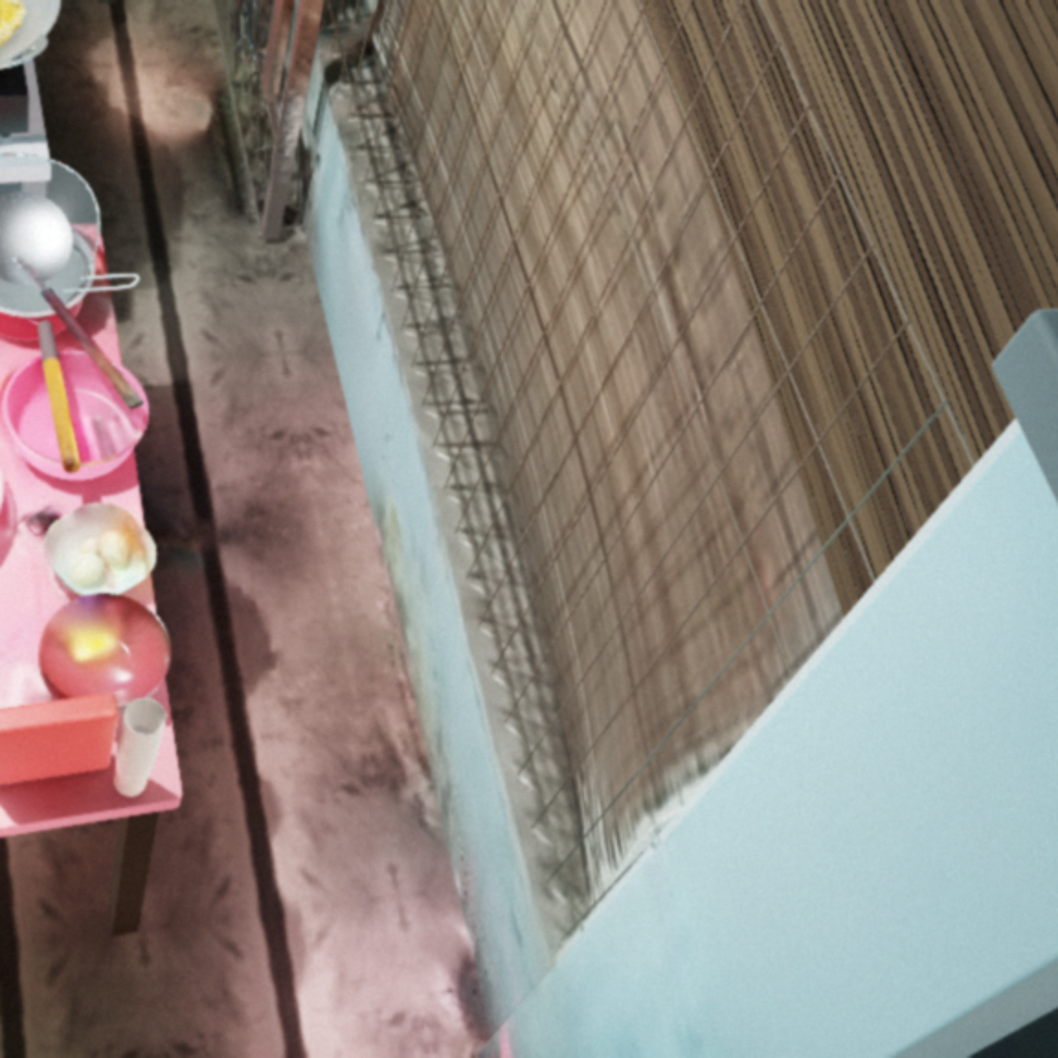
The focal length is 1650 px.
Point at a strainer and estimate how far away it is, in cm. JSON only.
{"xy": [41, 180], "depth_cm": 259.3}
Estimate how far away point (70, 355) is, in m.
2.510
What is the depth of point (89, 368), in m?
2.532
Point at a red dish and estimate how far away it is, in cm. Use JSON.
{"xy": [138, 660], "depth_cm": 228.0}
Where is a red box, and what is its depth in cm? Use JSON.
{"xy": [37, 752], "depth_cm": 212.3}
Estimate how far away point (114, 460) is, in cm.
243.4
